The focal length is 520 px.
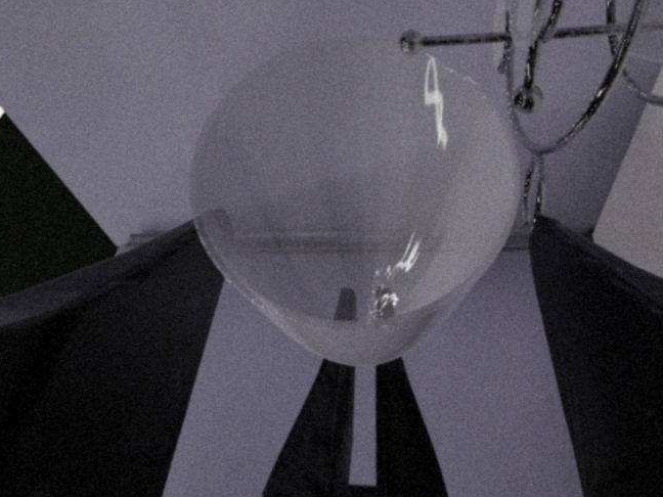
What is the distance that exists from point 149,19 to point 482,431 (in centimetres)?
73.8

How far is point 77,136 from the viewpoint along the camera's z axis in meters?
0.83

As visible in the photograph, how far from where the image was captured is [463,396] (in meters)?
0.84

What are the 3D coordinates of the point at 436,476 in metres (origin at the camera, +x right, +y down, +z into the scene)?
(0.036, 0.074, 0.185)

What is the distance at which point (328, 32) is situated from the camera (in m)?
0.62

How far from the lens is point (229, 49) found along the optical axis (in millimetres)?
658

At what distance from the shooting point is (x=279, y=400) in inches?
34.84

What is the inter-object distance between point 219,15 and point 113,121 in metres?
0.28

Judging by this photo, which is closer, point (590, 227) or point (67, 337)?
point (67, 337)

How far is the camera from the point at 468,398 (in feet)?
2.74

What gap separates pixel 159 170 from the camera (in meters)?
0.89

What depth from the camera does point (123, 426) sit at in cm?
10.3

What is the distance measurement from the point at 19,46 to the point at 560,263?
78.3cm

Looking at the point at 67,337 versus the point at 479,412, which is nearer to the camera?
the point at 67,337

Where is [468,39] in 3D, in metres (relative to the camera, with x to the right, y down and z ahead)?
(0.077, -0.119, 0.269)

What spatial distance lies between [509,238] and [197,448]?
609mm

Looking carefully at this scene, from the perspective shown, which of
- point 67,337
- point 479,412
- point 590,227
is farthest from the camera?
point 590,227

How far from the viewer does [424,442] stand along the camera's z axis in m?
0.19

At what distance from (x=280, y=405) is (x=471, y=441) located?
0.30m

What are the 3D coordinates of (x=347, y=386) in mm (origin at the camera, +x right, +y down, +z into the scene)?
(7, 50, 208)

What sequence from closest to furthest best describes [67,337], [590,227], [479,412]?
[67,337] < [479,412] < [590,227]

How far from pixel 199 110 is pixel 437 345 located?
534 mm
